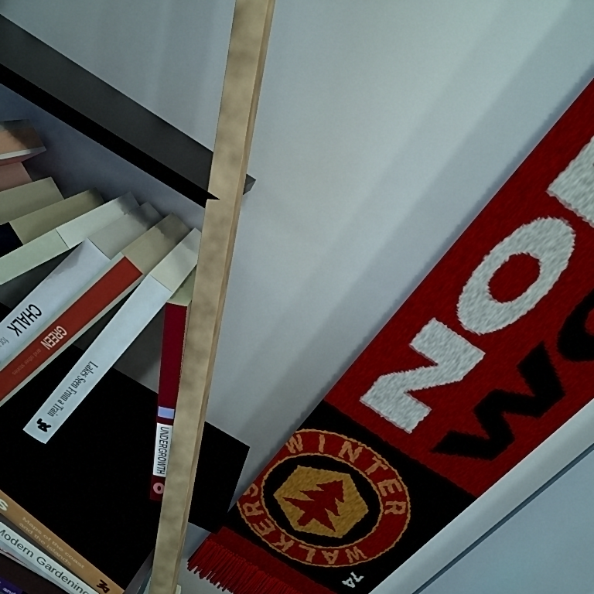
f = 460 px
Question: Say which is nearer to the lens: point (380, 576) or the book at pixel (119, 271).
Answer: The book at pixel (119, 271) is closest.

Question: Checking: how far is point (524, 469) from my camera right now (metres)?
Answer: Maybe 0.533 meters.

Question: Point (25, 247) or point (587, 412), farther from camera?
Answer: It would be point (587, 412).

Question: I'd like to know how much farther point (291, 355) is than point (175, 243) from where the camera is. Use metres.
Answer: By about 0.084 meters.

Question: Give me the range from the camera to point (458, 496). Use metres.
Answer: Roughly 0.468 meters from the viewpoint.

